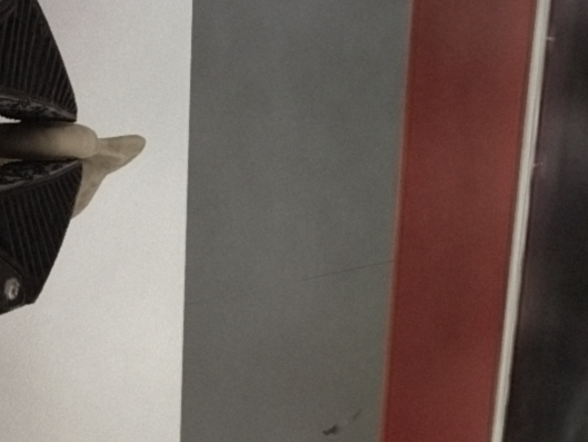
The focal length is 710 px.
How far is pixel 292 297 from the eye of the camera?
1906 mm

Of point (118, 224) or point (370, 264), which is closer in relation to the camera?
point (118, 224)

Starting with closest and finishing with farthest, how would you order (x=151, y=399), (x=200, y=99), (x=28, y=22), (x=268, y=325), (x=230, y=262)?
(x=28, y=22) < (x=151, y=399) < (x=200, y=99) < (x=230, y=262) < (x=268, y=325)

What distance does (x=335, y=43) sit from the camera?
1.867 m

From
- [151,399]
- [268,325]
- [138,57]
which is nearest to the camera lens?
[138,57]

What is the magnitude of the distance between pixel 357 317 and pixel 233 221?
0.624m

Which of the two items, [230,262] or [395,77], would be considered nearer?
[230,262]

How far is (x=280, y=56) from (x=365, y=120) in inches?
15.33

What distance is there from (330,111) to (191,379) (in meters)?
0.774

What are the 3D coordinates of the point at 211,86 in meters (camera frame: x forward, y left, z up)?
(1.585, 0.183, 0.300)

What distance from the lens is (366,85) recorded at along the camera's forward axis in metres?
1.993

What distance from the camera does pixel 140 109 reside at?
1.690ft

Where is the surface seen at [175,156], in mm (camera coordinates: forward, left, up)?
(544, 91, 49)

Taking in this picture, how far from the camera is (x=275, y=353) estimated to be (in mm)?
1889

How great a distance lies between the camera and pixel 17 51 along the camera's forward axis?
15.1 cm

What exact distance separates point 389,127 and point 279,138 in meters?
0.471

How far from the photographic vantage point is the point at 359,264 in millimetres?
2105

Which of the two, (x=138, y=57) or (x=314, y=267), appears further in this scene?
(x=314, y=267)

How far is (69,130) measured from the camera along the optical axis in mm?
188

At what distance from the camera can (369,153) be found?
205.5cm

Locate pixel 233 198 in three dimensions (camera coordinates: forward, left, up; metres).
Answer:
(1.690, 0.142, 0.053)

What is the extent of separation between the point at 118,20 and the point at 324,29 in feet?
4.585

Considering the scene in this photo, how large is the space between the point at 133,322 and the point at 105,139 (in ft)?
1.110
